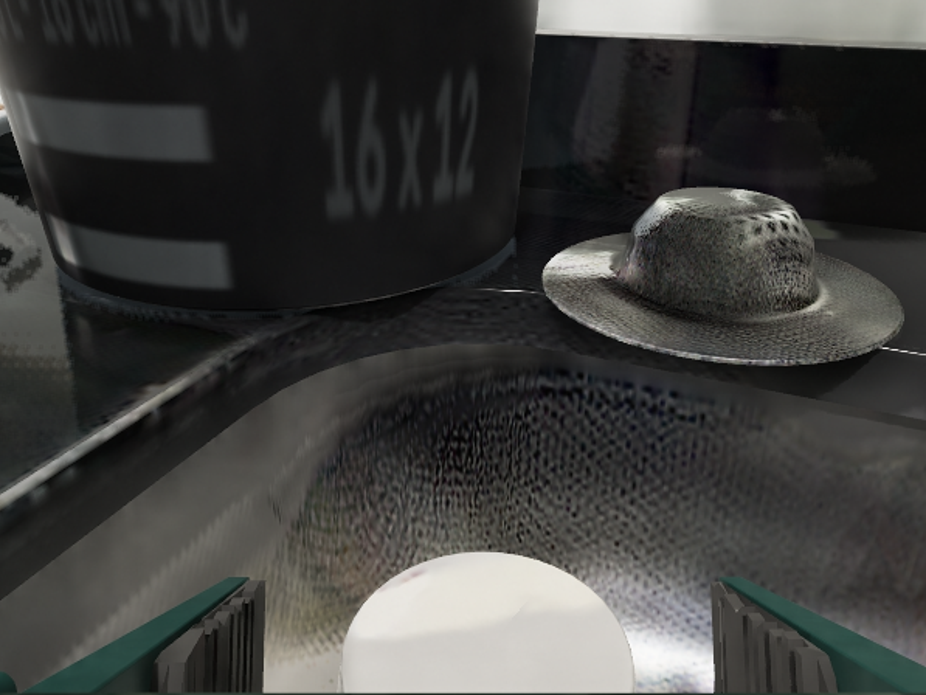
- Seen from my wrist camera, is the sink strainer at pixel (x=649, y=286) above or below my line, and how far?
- 7.5 centimetres up
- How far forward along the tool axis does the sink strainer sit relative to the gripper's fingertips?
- 5.0 centimetres
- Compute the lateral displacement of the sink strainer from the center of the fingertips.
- 4.4 centimetres right
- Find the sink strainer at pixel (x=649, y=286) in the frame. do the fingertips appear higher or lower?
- lower
